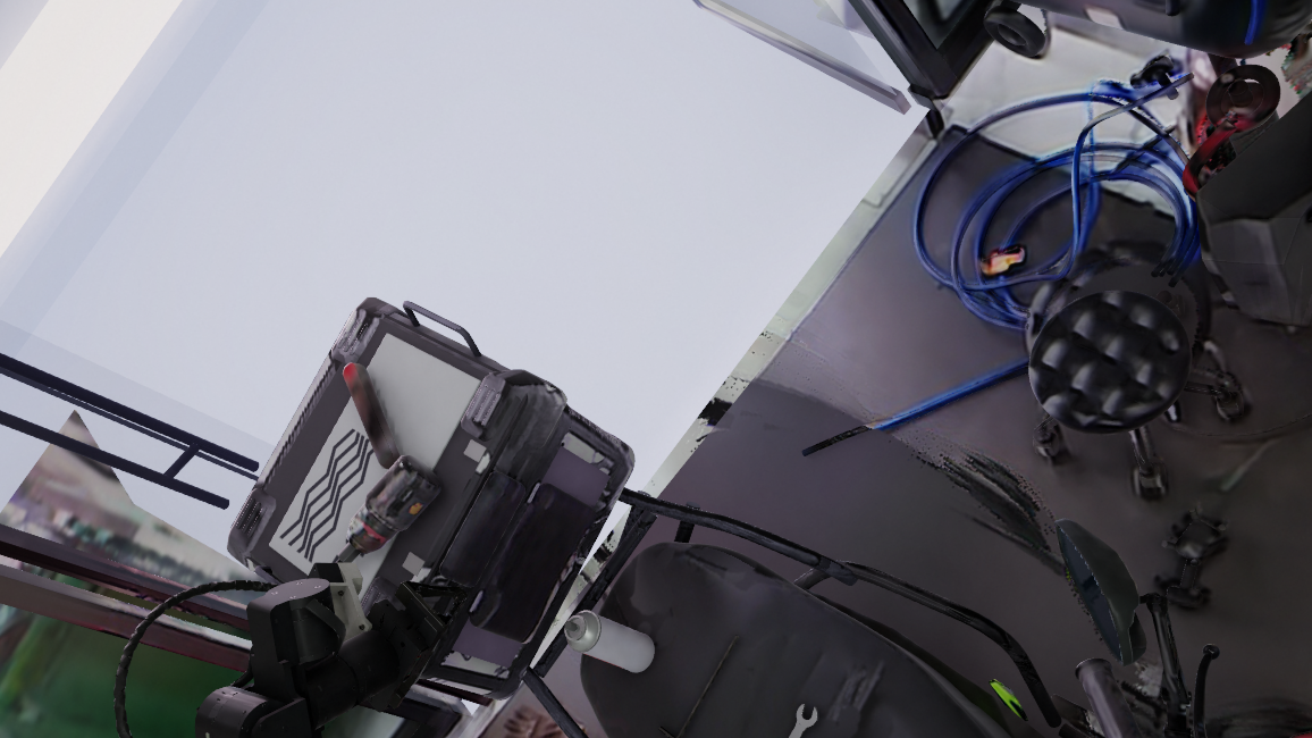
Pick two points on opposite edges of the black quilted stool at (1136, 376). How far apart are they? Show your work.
Real size: about 28.0 cm
Edges: (1136, 292), (1136, 455)
Apparent size = 455 - 292 = 163 px
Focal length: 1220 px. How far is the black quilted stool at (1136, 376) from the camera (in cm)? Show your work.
Distance from the camera = focal length * real size / apparent size = 1220 * 28.0 / 163 = 209.6 cm
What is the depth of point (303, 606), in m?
1.055
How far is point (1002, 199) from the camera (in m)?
2.532
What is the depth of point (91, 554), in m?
2.147
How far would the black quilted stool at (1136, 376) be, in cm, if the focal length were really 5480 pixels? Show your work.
Distance from the camera = focal length * real size / apparent size = 5480 * 28.0 / 163 = 941.3 cm
